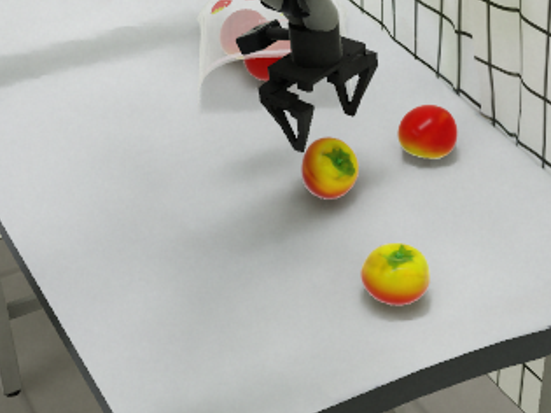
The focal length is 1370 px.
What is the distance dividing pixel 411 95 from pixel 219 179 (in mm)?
302

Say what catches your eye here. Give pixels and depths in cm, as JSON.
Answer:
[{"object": "tomato", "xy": [380, 272], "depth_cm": 144.4}]

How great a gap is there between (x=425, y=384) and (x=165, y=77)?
0.638 m

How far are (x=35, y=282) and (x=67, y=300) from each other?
5.6 centimetres

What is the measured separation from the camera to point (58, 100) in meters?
1.813

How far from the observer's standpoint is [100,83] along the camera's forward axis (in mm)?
1843

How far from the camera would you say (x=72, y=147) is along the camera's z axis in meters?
1.725

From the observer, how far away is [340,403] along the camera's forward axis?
136.2 cm

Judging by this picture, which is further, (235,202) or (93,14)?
(93,14)

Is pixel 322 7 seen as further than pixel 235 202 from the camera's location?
No

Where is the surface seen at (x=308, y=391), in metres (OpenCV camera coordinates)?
(0.033, 0.186, 1.374)

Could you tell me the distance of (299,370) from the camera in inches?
55.05

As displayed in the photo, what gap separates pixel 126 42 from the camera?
6.315 feet

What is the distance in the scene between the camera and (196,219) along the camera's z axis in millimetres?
1601

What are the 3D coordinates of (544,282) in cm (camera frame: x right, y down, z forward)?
(29.4, 8.3, 149.4)

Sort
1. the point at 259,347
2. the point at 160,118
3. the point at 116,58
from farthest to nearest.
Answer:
the point at 116,58
the point at 160,118
the point at 259,347

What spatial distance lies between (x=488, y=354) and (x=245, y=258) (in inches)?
11.66

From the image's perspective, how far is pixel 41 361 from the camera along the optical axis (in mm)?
2483
